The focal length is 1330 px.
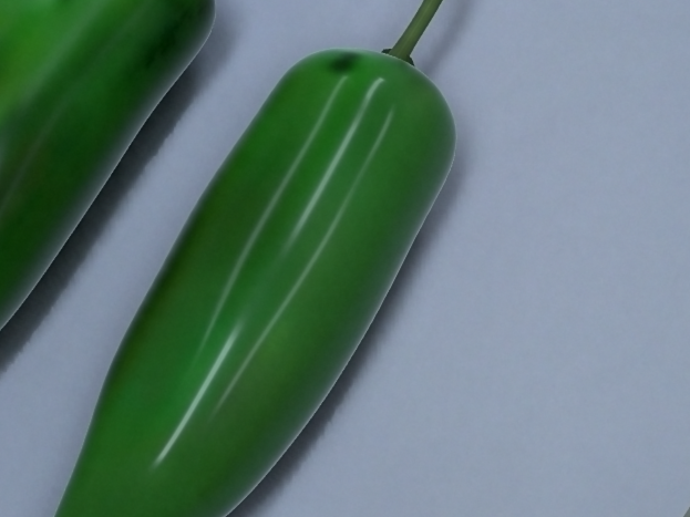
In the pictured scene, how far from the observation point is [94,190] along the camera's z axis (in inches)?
10.61

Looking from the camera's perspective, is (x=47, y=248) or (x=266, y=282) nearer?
(x=266, y=282)

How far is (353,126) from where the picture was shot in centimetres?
25.1

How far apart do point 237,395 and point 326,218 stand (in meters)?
0.036

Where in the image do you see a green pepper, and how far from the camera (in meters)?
(270, 326), 0.239 meters

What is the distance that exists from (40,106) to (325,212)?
5.9cm

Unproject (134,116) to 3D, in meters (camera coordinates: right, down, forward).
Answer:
(-0.043, -0.029, 0.271)

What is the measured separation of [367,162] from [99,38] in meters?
0.060

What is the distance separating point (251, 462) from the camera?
243 millimetres

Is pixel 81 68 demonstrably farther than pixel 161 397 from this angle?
Yes

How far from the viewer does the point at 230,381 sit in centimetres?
23.6

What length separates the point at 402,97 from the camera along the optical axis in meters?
0.255

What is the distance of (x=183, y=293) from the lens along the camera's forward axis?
0.243 metres

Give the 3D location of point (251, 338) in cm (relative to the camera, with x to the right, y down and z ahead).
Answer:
(-1.7, 1.4, 23.7)

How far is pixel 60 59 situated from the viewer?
0.258 meters

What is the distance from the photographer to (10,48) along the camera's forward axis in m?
0.257

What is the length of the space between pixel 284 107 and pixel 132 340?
53 mm

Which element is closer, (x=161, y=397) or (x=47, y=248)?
(x=161, y=397)
